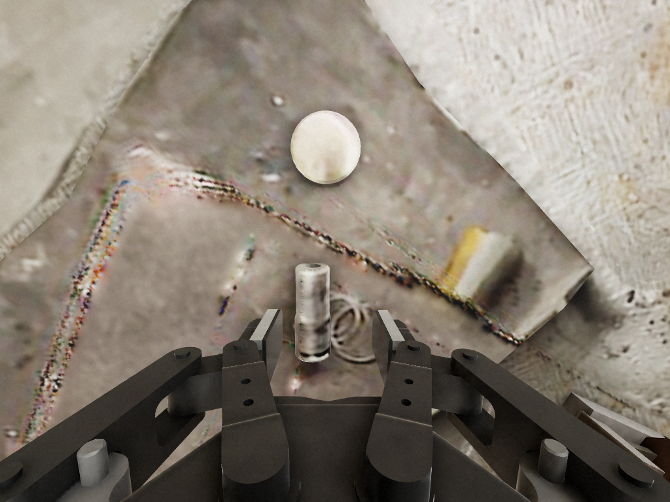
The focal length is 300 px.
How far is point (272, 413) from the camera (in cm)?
6.8
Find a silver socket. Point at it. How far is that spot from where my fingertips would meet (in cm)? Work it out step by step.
Where the fingertips would meet: at (327, 331), depth ≈ 15.1 cm
Silver socket: at (309, 321), depth ≈ 17.8 cm
Ahead = object depth - fingertip depth = 17.8 - 15.1 = 2.7 cm
Right of the fingertips ≈ -1.2 cm
Down from the fingertips ≈ 0.1 cm
Straight-line distance = √(ahead² + right² + down²) = √(2.7² + (-1.2)² + 0.1²) = 3.0 cm
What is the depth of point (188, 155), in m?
0.180
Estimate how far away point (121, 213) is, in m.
0.185
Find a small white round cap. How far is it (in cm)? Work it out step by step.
Position in the image: (326, 150)
Edge pixels: (300, 121), (350, 172)
Size in pixels = √((350 - 300)² + (172 - 121)²) = 71 px
True size ≈ 4.0 cm
Distance from the camera = focal length × true size / size in pixels = 300 × 4.0 / 71 = 16.9 cm
